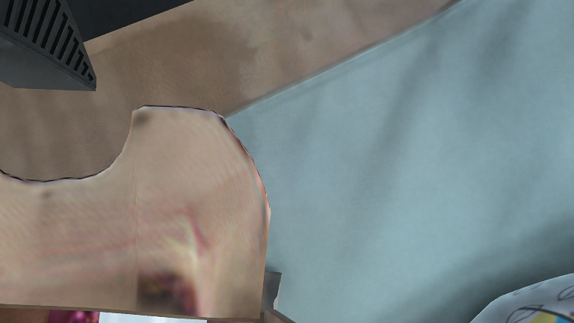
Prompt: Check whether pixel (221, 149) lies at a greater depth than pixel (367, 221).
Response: No

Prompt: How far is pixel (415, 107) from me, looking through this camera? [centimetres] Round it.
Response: 31 centimetres

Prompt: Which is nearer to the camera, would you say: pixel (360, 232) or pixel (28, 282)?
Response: Pixel (28, 282)

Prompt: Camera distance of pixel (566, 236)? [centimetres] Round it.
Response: 30 centimetres

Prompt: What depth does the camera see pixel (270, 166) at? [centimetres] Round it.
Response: 30 centimetres

